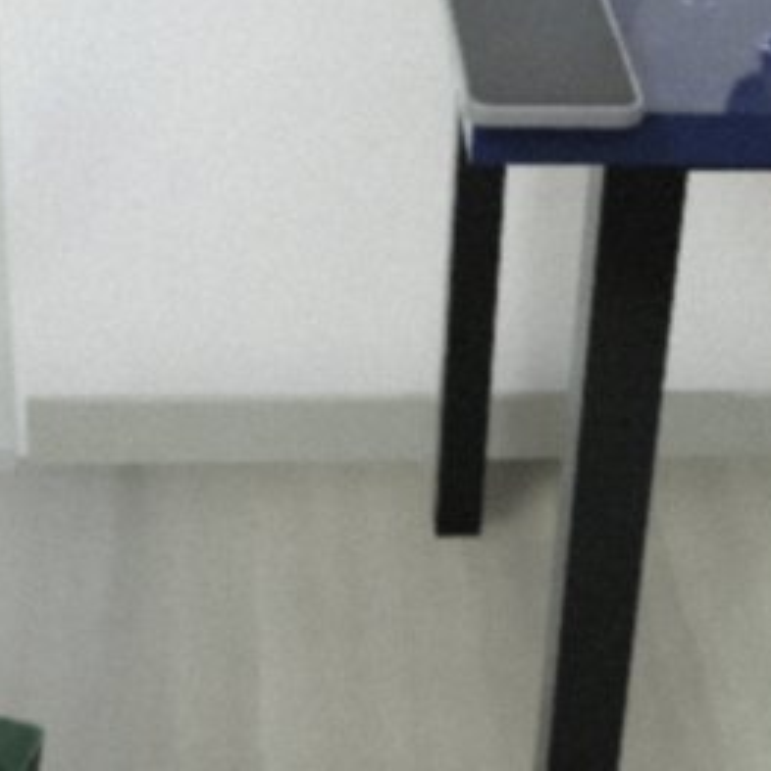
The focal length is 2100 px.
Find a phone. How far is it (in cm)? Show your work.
Position in the image: (542, 36)
Edges: (450, 44), (620, 44)
Apparent size = 620 - 450 = 170 px
True size ≈ 7.5 cm
Depth = focal length · true size / apparent size = 2100 · 7.5 / 170 = 92.6 cm
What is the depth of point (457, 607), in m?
1.767
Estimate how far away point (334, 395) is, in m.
1.916
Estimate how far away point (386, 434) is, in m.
1.932
